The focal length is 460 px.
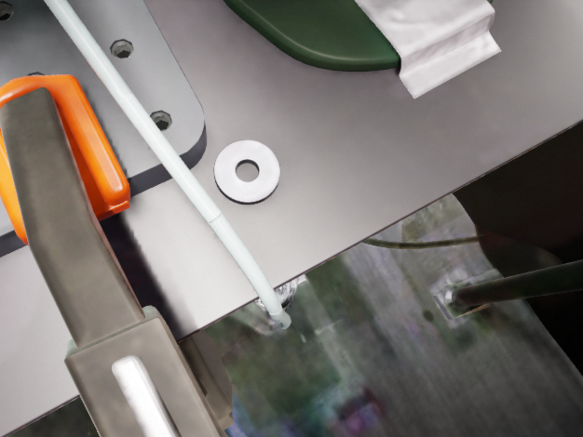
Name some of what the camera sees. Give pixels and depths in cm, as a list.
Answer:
- washer [264, 159]: 13.9 cm

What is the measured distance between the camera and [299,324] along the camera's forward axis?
3.155ft

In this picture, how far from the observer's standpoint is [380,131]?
5.89 inches

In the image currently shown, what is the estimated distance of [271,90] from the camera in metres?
0.149

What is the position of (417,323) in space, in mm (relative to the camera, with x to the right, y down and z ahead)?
(271, 225, 990)

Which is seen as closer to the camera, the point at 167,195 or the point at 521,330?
the point at 167,195

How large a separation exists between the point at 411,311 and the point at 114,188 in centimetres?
95.5

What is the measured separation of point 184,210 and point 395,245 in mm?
916

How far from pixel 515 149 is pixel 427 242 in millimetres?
891

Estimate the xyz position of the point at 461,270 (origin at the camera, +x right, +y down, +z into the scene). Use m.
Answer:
(0.380, 0.116, 1.030)

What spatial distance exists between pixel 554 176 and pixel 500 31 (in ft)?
2.345

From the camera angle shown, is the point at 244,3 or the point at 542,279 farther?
the point at 542,279

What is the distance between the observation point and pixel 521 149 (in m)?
0.154

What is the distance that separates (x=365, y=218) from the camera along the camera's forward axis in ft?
0.465

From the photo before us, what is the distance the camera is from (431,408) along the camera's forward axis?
950mm

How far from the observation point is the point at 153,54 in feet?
0.441

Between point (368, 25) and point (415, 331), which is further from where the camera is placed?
point (415, 331)

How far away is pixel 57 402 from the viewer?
12.0 centimetres
